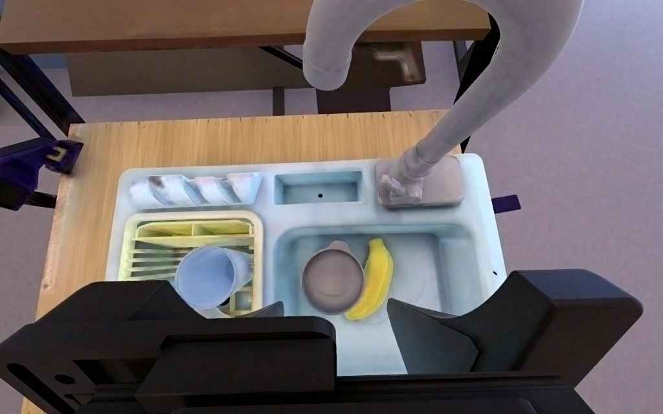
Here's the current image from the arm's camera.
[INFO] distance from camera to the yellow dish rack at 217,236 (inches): 8.1
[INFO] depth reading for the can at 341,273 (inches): 8.6
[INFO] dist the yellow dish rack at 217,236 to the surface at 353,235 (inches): 6.0
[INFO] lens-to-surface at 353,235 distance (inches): 10.7
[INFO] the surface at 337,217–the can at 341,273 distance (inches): 2.3
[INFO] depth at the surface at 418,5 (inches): 10.6
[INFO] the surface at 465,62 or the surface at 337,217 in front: surface at 337,217
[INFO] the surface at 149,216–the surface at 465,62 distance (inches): 59.3
